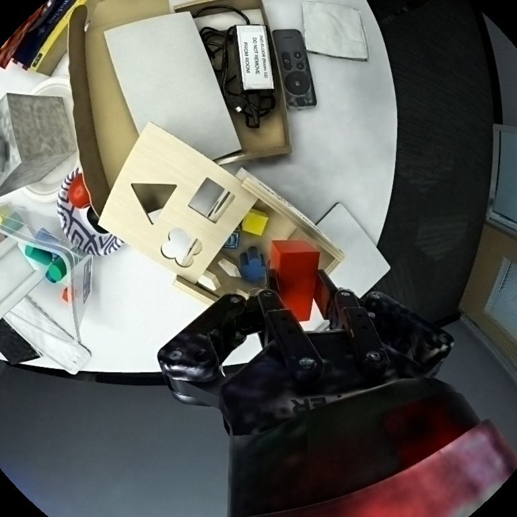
> Is the blue clover block at (248,266) to the gripper's left or to its right?
left
> Are the gripper fingertips closer than 17 cm to the white flat box at (182,105)?
no
> Gripper needs to face the grey tissue box at (38,128). What's the shift across and up/down? No need to be exact.
left: 33 cm; up: 18 cm
